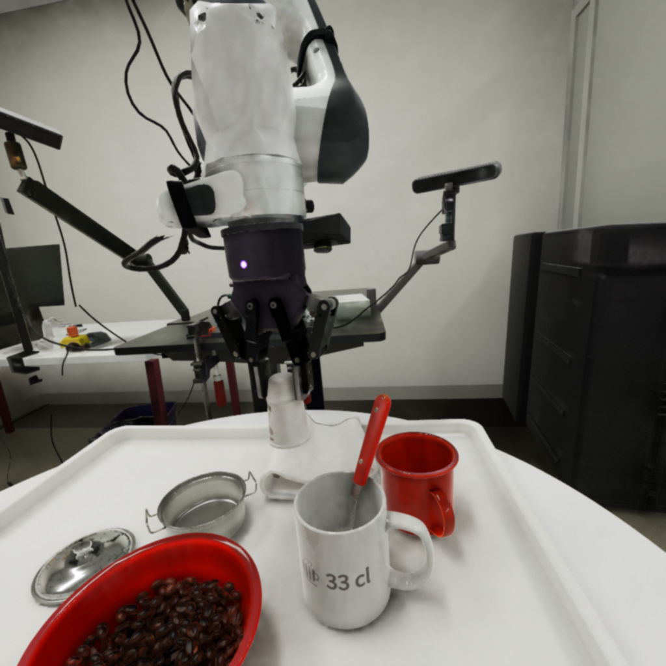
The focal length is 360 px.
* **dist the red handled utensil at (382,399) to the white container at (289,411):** 95 mm
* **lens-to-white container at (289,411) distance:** 359 mm
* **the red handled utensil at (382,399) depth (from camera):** 337 mm
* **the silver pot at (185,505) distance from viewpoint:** 451 mm
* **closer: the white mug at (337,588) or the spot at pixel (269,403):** The white mug at (337,588)
